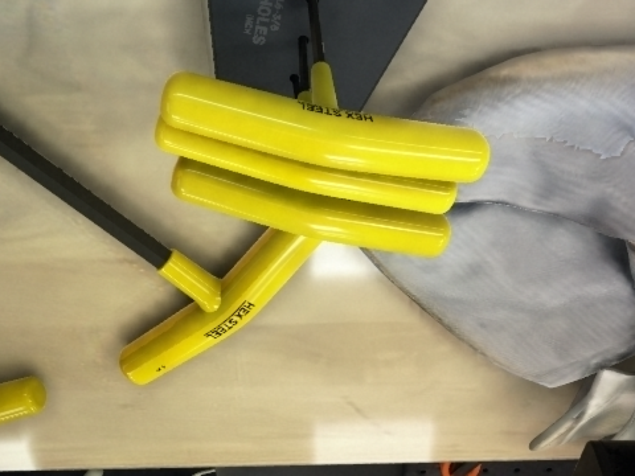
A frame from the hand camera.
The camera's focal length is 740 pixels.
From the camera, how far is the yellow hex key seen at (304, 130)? 0.167 m
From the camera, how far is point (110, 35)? 0.281 m
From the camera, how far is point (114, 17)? 0.277 m
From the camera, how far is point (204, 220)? 0.330 m
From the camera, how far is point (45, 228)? 0.330 m
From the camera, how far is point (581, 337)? 0.344 m
